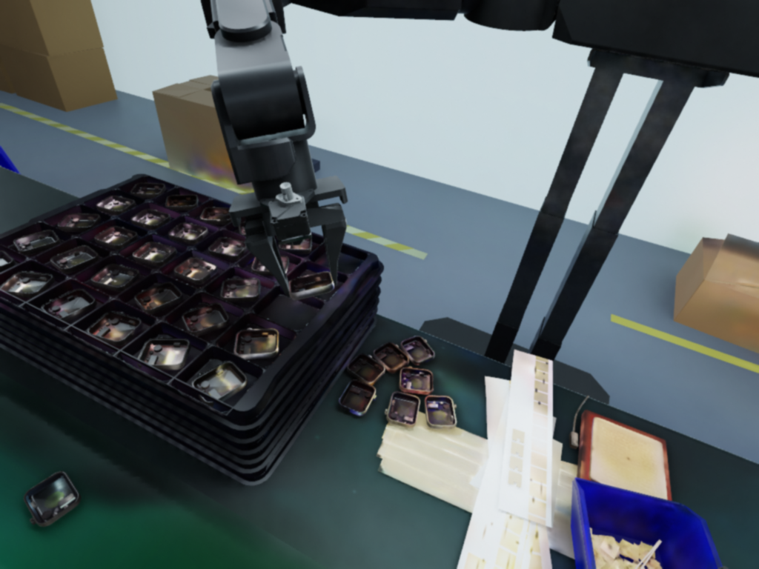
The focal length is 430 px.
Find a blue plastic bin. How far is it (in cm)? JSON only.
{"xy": [691, 543], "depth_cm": 40.4}
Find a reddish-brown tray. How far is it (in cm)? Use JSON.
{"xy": [586, 432], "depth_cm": 52.7}
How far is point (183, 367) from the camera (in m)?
0.43
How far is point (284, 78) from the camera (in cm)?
33.3
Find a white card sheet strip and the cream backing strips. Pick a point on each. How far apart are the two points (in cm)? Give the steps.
White card sheet strip: at (524, 416), depth ≈ 54.4 cm
Cream backing strips: at (408, 461), depth ≈ 48.8 cm
Gap across the image ≈ 15.6 cm
Depth gap = 54.4 - 48.8 = 5.6 cm
Total distance = √(gap across the image² + depth gap²) = √(15.6² + 5.6²) = 16.6 cm
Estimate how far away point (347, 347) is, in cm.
57.9
